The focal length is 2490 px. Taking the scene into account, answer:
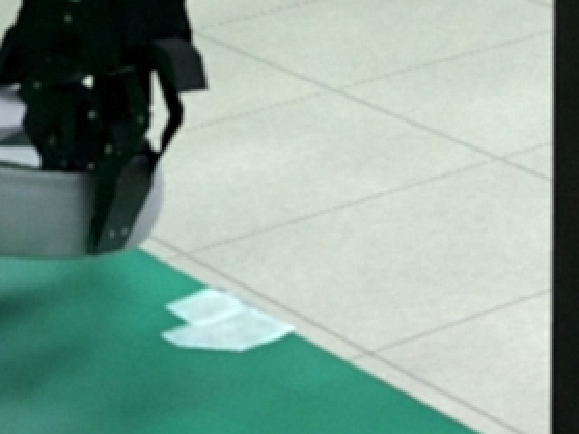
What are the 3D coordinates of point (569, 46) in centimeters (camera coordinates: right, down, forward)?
(20.7, -12.6, 183.2)

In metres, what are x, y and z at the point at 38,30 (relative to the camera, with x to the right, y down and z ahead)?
(-0.132, -0.098, 1.319)

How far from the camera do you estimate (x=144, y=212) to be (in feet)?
4.583

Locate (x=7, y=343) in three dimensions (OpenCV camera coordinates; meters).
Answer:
(-0.161, 0.072, 1.433)

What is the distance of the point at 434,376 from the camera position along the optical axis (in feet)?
10.669

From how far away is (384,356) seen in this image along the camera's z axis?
3.316 meters

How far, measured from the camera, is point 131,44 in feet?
4.261

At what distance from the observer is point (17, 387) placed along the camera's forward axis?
1.379 meters

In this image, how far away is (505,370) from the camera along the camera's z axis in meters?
3.262

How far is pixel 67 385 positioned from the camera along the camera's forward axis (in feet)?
4.526

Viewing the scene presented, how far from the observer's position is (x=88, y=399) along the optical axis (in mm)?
1362

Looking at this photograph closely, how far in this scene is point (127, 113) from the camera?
133.3 cm
